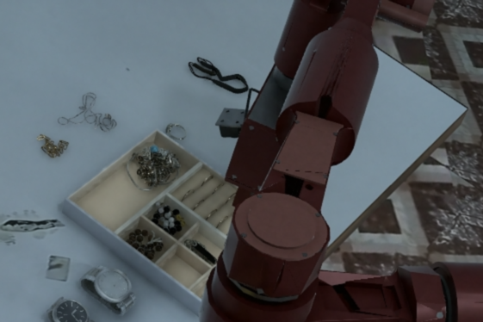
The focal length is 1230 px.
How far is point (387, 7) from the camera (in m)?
1.050
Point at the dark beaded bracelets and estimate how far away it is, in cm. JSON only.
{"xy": [144, 233], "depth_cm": 126.4}
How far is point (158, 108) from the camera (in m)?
1.410
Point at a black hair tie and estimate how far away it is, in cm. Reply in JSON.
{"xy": [212, 66], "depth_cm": 147.1}
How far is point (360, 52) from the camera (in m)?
0.945
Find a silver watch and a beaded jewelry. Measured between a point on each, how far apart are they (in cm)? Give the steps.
Silver watch: pixel (102, 286), depth ≈ 118.6 cm
Beaded jewelry: pixel (180, 224), depth ≈ 128.3 cm
Gap across the image ≈ 8.8 cm
Depth gap = 128.3 - 118.6 = 9.7 cm
Distance = √(gap across the image² + depth gap²) = √(8.8² + 9.7²) = 13.1 cm
